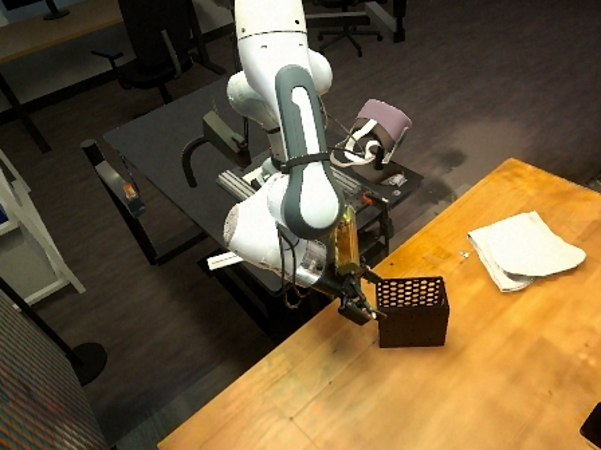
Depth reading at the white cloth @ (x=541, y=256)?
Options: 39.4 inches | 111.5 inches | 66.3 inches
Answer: 39.4 inches
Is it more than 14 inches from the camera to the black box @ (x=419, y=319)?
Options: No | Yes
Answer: Yes
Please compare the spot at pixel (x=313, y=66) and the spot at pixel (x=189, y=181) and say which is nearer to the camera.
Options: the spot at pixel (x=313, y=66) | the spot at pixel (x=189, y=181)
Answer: the spot at pixel (x=313, y=66)
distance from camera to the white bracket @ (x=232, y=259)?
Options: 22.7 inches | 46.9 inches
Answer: 46.9 inches
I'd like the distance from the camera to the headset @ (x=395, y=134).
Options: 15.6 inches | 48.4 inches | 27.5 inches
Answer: 48.4 inches
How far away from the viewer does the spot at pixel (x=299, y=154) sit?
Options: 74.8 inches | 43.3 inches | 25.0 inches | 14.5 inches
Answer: 25.0 inches
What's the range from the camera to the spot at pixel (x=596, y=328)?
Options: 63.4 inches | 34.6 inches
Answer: 34.6 inches
